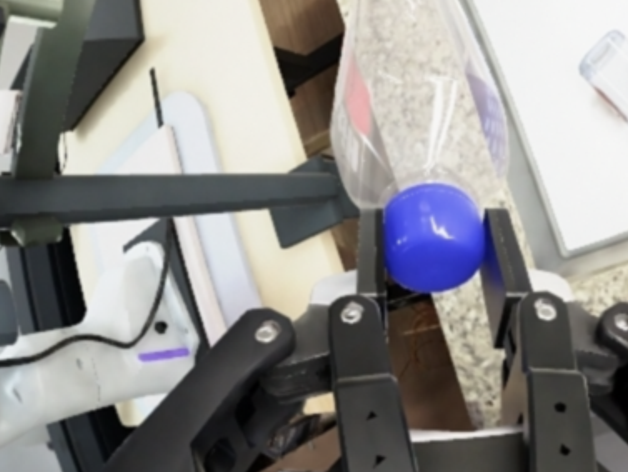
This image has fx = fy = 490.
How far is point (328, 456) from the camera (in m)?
0.785
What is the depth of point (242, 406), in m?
0.100
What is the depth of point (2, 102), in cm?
23.5
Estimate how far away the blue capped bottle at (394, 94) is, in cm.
17.5
